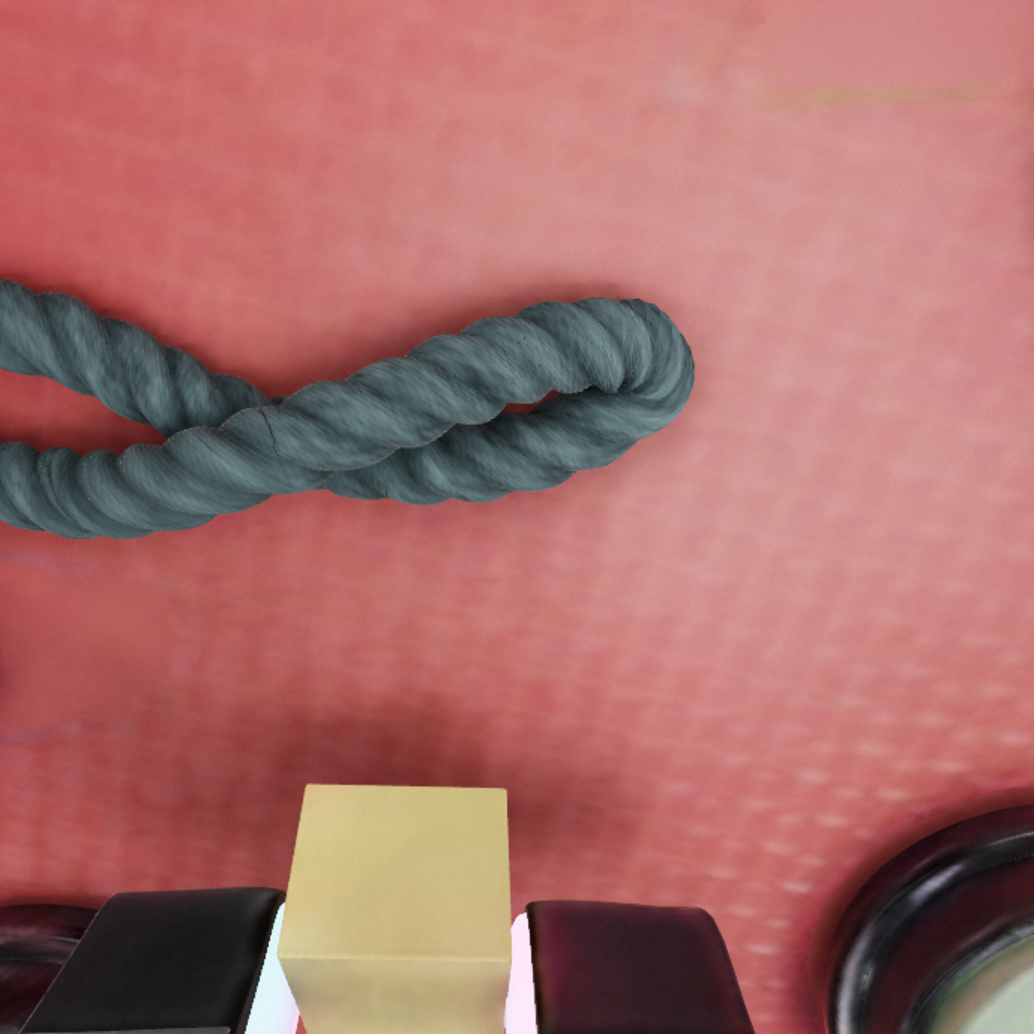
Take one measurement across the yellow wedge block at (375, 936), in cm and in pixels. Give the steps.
Physical span ≈ 3.1 cm
Edges: (279, 934), (511, 941)
Span in pixels = √((511 - 279)² + (941 - 934)²) = 232 px
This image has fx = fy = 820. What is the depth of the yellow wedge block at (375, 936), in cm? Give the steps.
Distance from the camera = focal length × physical span / span in pixels = 820 × 3.1 / 232 = 11.0 cm
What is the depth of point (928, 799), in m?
0.154
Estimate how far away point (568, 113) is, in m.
0.113
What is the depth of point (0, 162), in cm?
11.5
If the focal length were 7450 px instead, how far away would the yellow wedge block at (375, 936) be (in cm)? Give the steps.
Distance from the camera = focal length × physical span / span in pixels = 7450 × 3.1 / 232 = 99.5 cm
